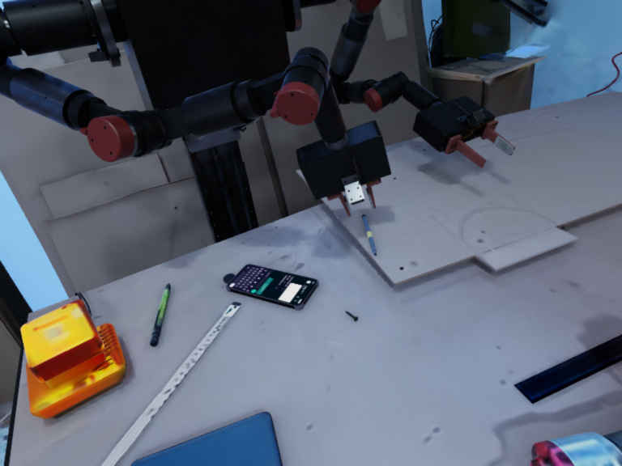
The surface at (230, 49) is how far from the camera, in centimetres?
Answer: ~75.3 centimetres
What's farther from the viewpoint: the black smartphone at (266, 289) or the orange-yellow battery pack at (53, 345)?
Answer: the black smartphone
Determine whether the orange-yellow battery charger at (45, 400) is positioned at a distance of less than 100 centimetres from the camera. Yes or no?
Answer: yes
